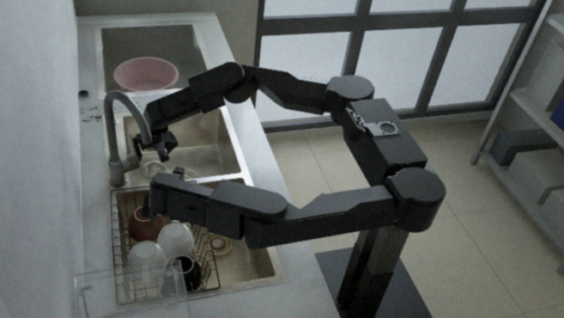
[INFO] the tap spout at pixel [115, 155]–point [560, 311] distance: 2.11 m.
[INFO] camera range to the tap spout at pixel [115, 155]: 1.45 m.
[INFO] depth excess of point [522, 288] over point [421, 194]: 1.29 m.
